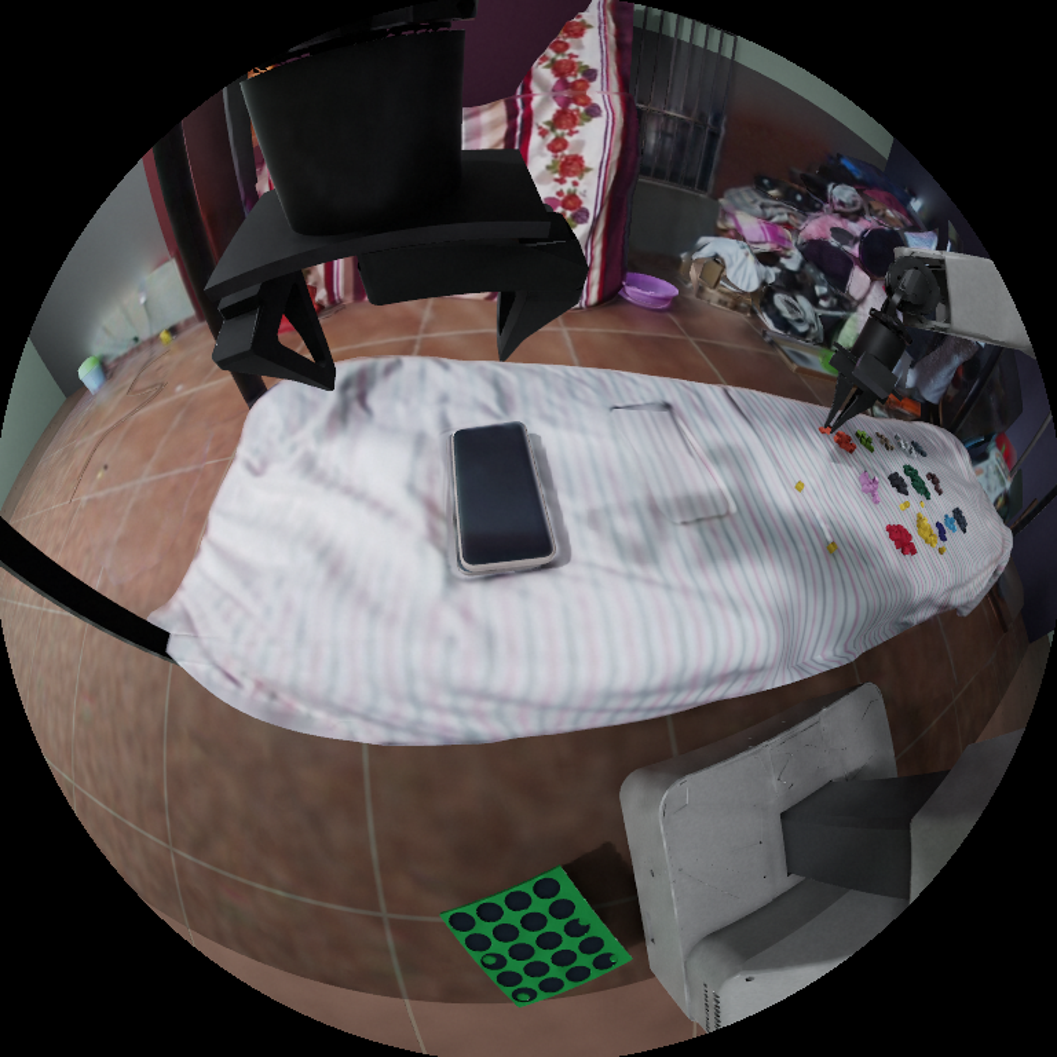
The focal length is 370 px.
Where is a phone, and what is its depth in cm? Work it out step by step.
Location: (487, 525)
Opposite edges: (455, 501), (542, 490)
Span in the image = √((542 − 455)² + (501 − 490)²) = 88 px
Real span ≈ 7.4 cm
Distance = focal length × real span / span in the image = 370 × 7.4 / 88 = 31.1 cm
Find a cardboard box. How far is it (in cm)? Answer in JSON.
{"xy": [716, 284], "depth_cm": 160.4}
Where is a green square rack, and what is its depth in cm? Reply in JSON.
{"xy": [569, 943], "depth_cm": 30.6}
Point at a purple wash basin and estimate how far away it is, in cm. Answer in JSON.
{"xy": [646, 292], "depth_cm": 148.6}
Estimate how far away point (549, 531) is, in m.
0.29
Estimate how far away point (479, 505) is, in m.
0.30
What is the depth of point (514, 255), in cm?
8.9
